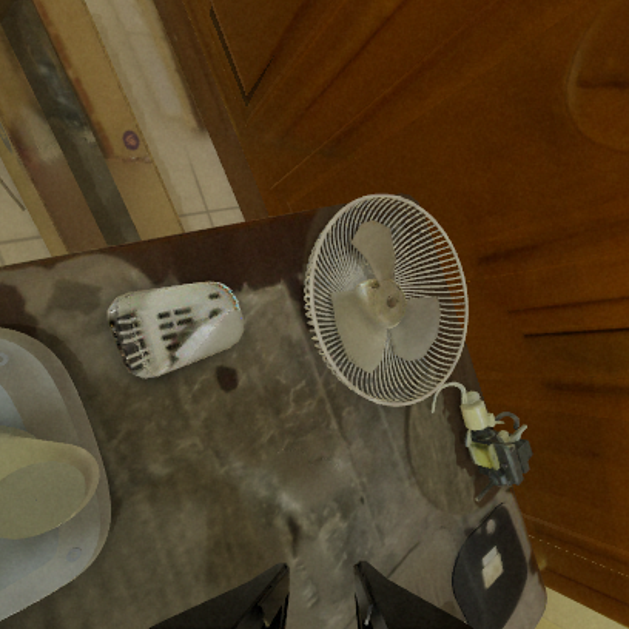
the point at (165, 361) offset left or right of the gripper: Left 12 cm.
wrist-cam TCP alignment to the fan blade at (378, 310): Right 4 cm / up 13 cm.
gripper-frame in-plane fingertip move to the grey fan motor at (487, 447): Right 18 cm / down 2 cm.
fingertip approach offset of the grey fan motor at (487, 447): 28 cm.
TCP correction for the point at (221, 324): Left 9 cm / up 12 cm.
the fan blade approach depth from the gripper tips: 19 cm.
